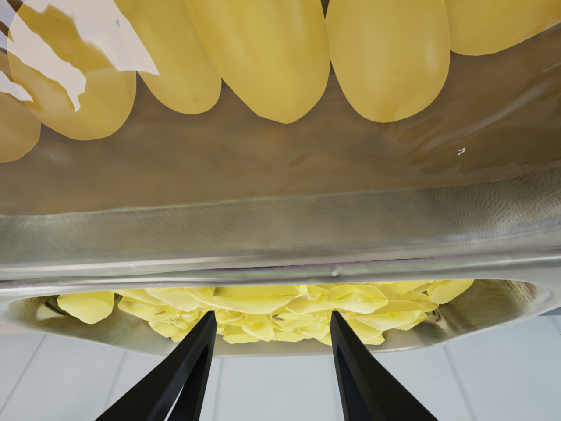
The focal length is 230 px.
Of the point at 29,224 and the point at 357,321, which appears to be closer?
the point at 29,224

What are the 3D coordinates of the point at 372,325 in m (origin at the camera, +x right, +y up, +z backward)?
(0.076, -0.094, -0.186)

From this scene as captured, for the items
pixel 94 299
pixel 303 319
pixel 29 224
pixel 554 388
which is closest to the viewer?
pixel 29 224

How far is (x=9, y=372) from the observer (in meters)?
0.56

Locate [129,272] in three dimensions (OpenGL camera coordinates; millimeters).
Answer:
(-58, -24, -87)

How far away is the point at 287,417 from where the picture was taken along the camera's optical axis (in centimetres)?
45.4

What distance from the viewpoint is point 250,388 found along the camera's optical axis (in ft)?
1.61

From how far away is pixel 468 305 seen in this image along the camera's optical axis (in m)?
0.17

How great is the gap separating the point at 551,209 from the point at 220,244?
0.11 m

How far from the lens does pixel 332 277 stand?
83 mm

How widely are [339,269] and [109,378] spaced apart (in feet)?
2.36

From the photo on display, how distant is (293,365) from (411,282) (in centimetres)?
46.1

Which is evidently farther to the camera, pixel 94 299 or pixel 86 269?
pixel 94 299

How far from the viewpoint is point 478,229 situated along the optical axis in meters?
0.08

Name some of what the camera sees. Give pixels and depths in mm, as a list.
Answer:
- potato wedge [356, 295]: 154 mm

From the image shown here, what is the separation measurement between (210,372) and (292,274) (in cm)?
57.7

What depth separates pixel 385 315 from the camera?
0.568ft

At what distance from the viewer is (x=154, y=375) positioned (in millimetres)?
78
